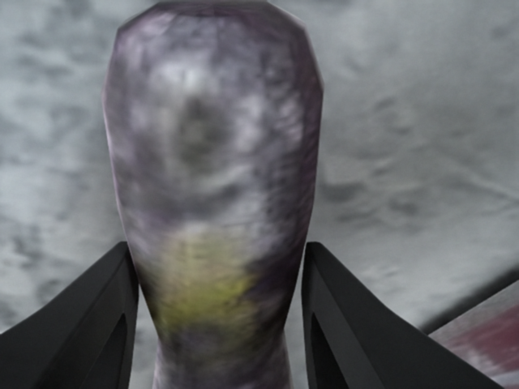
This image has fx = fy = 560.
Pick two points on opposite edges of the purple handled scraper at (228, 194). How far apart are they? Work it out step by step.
Actual size ≈ 3.3 cm
Endpoints: (116, 194), (315, 194)
Apparent size = 315 − 116 = 199 px
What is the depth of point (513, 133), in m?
0.139
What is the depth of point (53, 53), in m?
0.111
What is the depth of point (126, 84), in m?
0.078
